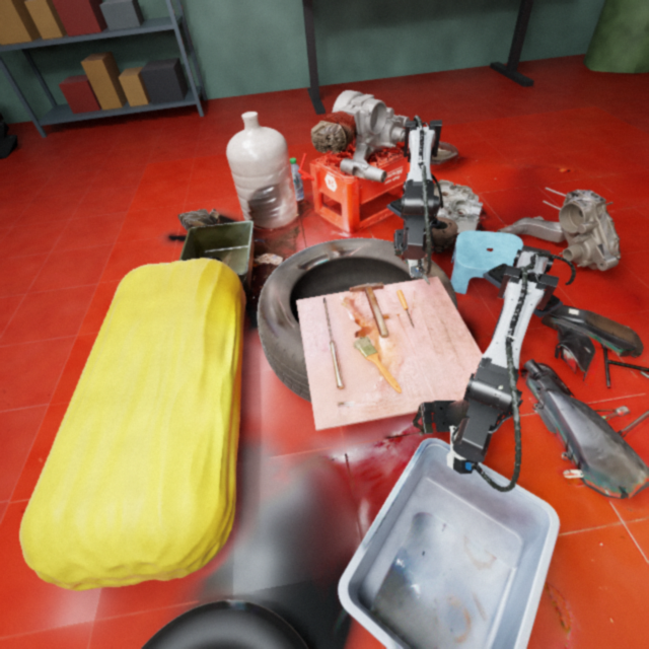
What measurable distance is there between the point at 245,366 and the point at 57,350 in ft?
2.336

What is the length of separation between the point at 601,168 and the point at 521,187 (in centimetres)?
47.8

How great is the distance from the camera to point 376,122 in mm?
1615

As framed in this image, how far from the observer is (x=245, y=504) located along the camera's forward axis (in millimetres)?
966

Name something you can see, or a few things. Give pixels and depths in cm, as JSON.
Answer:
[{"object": "yellow sack", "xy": [181, 333], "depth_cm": 102.1}, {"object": "large water jug", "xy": [249, 169], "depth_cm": 158.7}, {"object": "grey scooter engine", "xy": [339, 135], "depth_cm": 147.3}, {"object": "pink board", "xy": [450, 348], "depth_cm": 97.6}, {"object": "grey engine crankcase", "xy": [579, 212], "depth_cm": 145.2}]

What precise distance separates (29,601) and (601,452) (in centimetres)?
137.0

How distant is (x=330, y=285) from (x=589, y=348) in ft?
2.894

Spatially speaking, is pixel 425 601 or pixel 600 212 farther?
pixel 600 212

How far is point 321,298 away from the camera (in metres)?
1.144

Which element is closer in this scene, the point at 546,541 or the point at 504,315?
the point at 504,315

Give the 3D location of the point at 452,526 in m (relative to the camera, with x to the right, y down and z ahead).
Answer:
(0.301, 0.475, 0.897)

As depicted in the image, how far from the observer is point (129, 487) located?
2.437ft

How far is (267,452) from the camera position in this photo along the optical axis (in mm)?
1057

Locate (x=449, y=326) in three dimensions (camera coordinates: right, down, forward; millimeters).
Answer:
(337, 4, 1028)

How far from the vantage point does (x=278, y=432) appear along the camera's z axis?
1096 millimetres

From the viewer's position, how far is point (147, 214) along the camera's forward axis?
78.81 inches

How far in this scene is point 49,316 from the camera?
1504 mm

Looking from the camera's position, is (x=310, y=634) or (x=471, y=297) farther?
(x=471, y=297)
